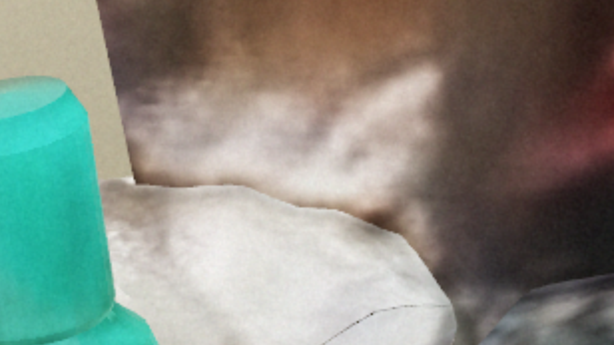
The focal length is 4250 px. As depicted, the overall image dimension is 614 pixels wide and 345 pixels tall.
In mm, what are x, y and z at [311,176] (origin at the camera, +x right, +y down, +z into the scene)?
(1, 1, 888)

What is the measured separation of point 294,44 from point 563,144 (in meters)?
0.059

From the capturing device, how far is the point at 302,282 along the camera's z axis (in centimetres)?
86.5

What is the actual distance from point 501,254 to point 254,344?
0.219 ft

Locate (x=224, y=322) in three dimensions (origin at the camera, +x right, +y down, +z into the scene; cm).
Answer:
(-1.7, 3.0, 85.1)

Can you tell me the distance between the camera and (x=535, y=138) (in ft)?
2.882

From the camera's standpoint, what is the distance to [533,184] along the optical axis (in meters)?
0.882

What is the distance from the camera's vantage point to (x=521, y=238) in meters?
0.887

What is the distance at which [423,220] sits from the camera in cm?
88.8

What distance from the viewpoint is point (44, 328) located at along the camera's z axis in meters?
0.765

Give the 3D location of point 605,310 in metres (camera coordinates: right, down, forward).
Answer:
(0.061, 0.028, 0.864)

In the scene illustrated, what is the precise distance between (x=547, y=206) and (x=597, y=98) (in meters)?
0.026

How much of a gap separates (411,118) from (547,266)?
43mm

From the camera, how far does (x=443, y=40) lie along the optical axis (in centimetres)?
87.3

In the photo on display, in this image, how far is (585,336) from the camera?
84.9 centimetres

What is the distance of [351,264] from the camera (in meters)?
0.873
